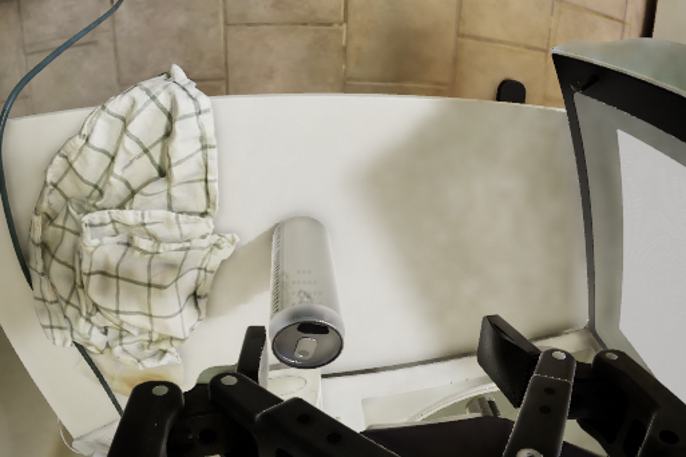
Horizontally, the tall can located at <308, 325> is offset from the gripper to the left.
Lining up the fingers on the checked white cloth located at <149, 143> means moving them 16.6 cm to the left and 8.3 cm up.
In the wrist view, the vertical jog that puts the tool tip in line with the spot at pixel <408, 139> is 8.4 cm up.
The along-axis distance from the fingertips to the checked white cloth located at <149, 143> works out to 22.1 cm.
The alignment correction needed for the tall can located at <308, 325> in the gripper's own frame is 2.2 cm to the left and 4.8 cm down.
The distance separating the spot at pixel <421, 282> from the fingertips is 31.6 cm.
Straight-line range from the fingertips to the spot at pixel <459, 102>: 27.5 cm.
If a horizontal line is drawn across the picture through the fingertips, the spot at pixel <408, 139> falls above it.
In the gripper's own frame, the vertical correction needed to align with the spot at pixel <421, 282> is 7.7 cm down.
